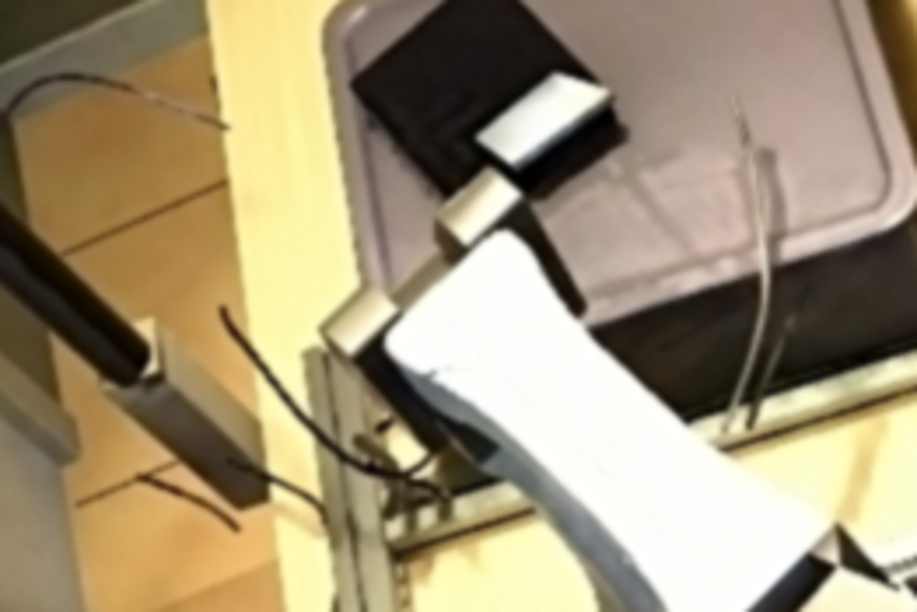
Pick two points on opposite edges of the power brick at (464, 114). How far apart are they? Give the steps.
Real size ≈ 11.6 cm
Opposite edges: (409, 162), (555, 37)
Size in pixels = √((555 - 409)² + (162 - 37)²) = 192 px
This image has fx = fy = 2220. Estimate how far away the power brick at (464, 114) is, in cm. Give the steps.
Distance from the camera = focal length × real size / size in pixels = 2220 × 11.6 / 192 = 134.1 cm
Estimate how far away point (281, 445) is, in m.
1.564
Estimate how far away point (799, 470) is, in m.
1.445
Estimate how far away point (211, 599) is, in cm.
247.2
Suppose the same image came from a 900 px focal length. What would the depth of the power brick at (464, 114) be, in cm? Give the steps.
Distance from the camera = focal length × real size / size in pixels = 900 × 11.6 / 192 = 54.4 cm
